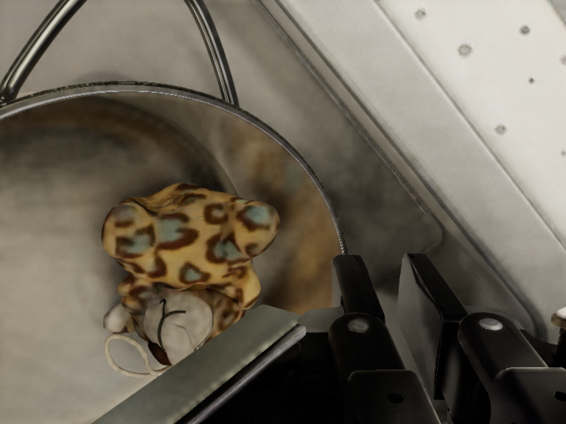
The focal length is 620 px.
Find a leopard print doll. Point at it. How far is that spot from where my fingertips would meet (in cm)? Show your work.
Where the fingertips would meet: at (378, 284), depth ~ 17.1 cm
Leopard print doll: at (197, 245), depth ~ 17.9 cm
Ahead = object depth - fingertip depth = 17.9 - 17.1 = 0.8 cm
Right of the fingertips ~ -5.1 cm
Down from the fingertips ~ -1.0 cm
Straight-line distance = sqrt(ahead**2 + right**2 + down**2) = sqrt(0.8**2 + (-5.1)**2 + (-1.0)**2) = 5.3 cm
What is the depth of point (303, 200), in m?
0.168
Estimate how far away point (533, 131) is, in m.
0.131
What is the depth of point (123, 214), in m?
0.172
